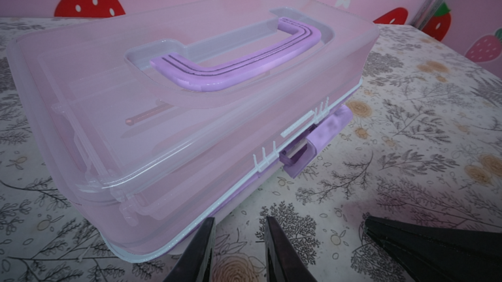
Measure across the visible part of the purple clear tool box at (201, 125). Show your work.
Physical span: about 21.1 cm
Edge pixels: (41, 156), (349, 97)
Apparent span = sqrt((349 - 41)^2 + (156 - 97)^2) = 314 px
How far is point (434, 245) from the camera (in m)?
0.11
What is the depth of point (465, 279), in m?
0.09
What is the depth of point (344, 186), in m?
0.21
